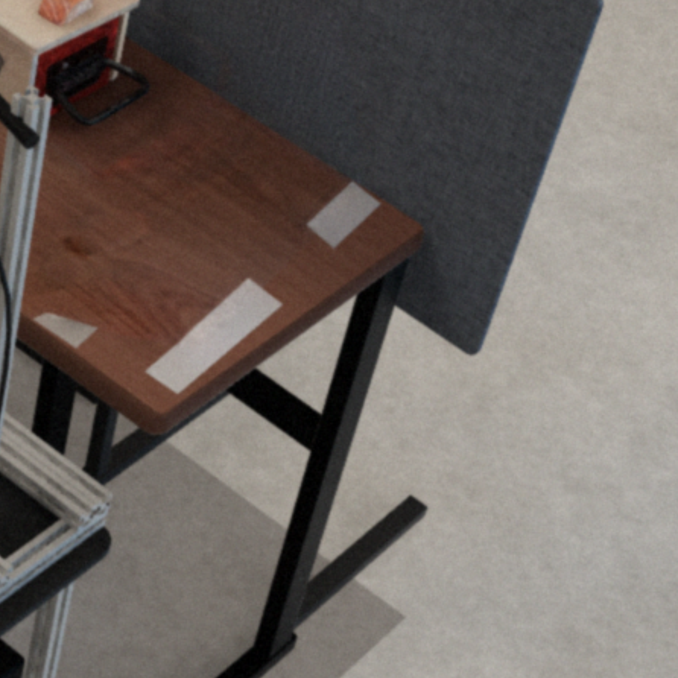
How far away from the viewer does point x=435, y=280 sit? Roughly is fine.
2.1 m.
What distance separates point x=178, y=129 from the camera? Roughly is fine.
2.1 m.
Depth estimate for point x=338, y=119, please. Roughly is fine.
2.0 m.
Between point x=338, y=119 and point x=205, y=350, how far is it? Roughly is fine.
0.3 m.
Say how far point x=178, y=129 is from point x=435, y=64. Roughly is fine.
0.3 m.
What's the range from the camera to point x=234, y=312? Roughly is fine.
1.9 m.
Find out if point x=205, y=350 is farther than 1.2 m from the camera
Yes.
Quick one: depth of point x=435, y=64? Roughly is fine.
1.9 m.
